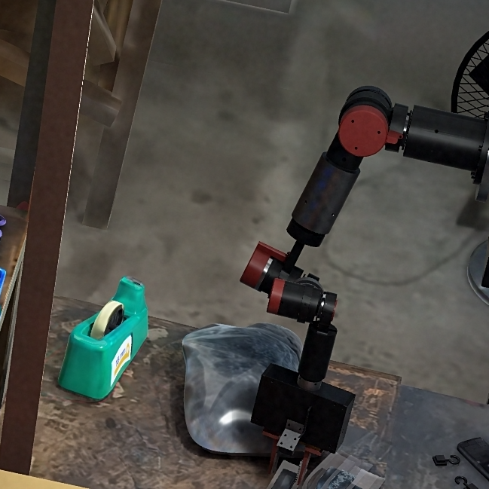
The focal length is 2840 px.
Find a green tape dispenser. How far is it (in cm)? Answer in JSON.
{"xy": [114, 353], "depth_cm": 449.0}
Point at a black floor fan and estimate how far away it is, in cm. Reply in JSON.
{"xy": [482, 78], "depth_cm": 589.7}
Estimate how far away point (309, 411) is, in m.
4.30
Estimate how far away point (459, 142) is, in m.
4.30
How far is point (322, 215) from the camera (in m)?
4.45
